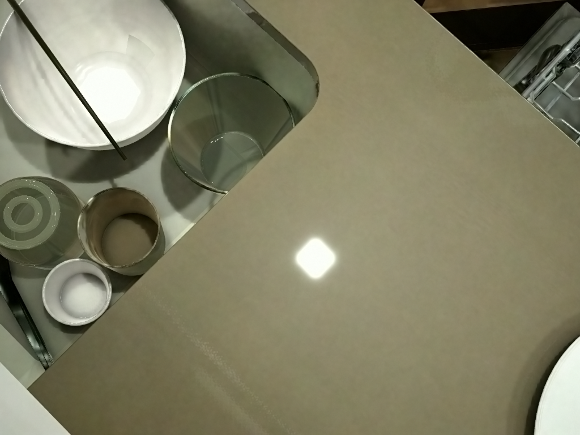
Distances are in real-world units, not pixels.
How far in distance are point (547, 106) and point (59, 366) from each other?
2.255ft

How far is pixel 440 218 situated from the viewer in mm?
526

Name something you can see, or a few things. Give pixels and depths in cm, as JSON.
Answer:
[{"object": "dishwasher rack", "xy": [547, 67], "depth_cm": 71.2}, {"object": "chopstick", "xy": [41, 42], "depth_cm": 65.8}, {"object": "brownish cylindrical container", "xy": [110, 230], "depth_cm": 72.6}, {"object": "small white dish", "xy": [72, 301], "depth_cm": 70.7}]

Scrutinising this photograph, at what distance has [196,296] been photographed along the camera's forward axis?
0.502m

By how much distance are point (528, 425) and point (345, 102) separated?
0.875 feet

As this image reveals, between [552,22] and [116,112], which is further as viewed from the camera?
[552,22]

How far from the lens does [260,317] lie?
0.502 metres

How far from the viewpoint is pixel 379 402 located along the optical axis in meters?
0.495

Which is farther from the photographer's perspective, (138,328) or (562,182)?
(562,182)

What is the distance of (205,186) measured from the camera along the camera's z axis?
2.095 feet

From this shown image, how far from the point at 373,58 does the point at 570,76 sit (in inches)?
36.94

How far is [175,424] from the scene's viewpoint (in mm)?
483

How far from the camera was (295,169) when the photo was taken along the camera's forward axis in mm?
527

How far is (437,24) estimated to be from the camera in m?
0.560

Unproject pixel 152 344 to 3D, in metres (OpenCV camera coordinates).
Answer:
(-0.095, 0.088, 0.493)

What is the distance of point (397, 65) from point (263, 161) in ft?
0.426

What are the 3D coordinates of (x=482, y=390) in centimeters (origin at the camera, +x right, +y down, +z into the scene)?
(13.5, 12.1, 50.2)

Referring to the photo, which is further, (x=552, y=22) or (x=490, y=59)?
(x=490, y=59)
